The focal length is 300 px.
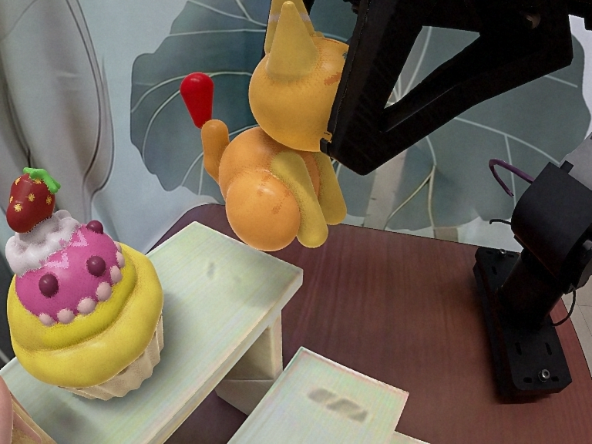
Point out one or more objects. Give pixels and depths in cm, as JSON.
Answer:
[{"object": "yellow toy", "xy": [92, 327], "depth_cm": 5.6}]

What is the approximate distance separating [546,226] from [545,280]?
0.062m

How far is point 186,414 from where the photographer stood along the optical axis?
76mm

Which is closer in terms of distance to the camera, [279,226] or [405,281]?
[279,226]

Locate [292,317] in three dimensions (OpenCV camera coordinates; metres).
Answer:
(-0.004, 0.101, 0.304)

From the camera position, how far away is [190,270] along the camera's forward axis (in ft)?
0.393

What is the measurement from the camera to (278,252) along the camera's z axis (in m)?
0.392

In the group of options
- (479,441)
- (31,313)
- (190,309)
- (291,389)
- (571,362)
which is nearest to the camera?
(31,313)

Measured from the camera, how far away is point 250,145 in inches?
3.00

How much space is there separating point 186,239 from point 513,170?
11.73 inches

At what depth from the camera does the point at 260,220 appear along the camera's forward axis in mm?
71

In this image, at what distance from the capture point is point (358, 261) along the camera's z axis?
37.9 centimetres

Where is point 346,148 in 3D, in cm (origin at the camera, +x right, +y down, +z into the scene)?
(1.0, -1.4, 5.7)

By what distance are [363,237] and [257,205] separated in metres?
0.368

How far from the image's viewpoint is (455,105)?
6.1 centimetres

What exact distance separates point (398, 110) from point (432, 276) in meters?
0.345

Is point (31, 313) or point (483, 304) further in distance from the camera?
point (483, 304)

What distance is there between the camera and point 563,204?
0.164m
